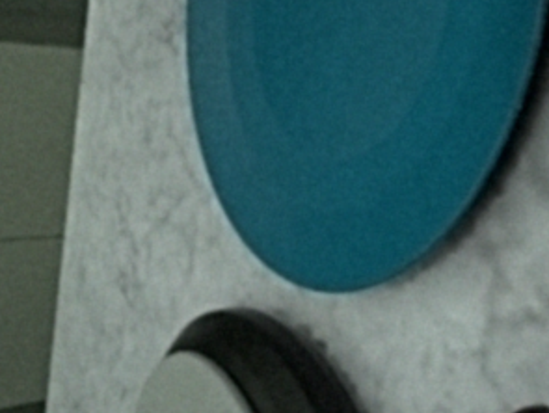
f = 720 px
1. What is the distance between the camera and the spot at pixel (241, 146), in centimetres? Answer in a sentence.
The scene depth at the spot at pixel (241, 146) is 37.4 centimeters.
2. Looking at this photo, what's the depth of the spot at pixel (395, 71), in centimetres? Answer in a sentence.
The scene depth at the spot at pixel (395, 71) is 27.2 centimeters.
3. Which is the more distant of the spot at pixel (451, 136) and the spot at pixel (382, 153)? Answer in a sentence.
Depth comparison of the spot at pixel (451, 136) and the spot at pixel (382, 153): the farther is the spot at pixel (382, 153).
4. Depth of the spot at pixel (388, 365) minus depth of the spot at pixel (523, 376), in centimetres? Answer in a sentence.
In this image, the spot at pixel (388, 365) is behind the spot at pixel (523, 376) by roughly 6.3 centimeters.
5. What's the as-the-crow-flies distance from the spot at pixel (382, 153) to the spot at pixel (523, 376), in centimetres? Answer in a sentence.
From the spot at pixel (382, 153) to the spot at pixel (523, 376) it is 9.9 centimeters.
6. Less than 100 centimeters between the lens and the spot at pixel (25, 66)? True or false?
false
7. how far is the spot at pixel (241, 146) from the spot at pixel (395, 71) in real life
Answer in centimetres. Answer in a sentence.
Measured point to point, the spot at pixel (395, 71) and the spot at pixel (241, 146) are 12.2 centimeters apart.
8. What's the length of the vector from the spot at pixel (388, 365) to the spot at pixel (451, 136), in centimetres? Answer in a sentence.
Taking depth into account, the spot at pixel (388, 365) and the spot at pixel (451, 136) are 10.6 centimeters apart.
